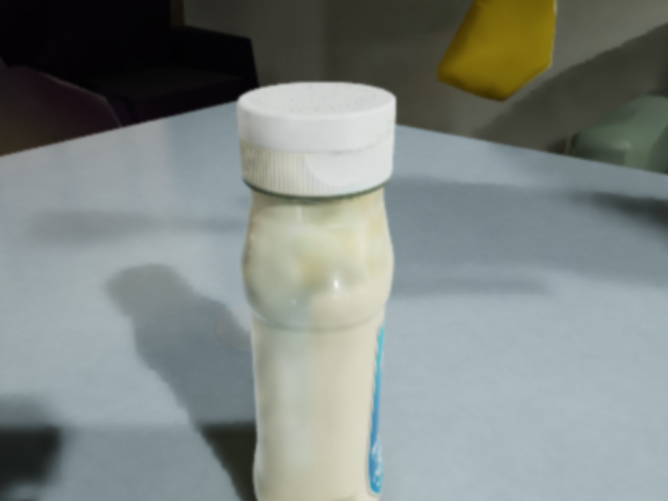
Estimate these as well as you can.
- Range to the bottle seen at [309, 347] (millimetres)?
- 156 millimetres.
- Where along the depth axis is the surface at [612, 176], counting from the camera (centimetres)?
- 51.7 centimetres.
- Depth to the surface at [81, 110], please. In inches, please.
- 56.3 inches.
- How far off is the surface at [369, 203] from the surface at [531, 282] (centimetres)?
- 22.4 centimetres.
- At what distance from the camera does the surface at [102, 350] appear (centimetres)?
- 28.3 centimetres.
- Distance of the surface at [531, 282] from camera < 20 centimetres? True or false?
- False.
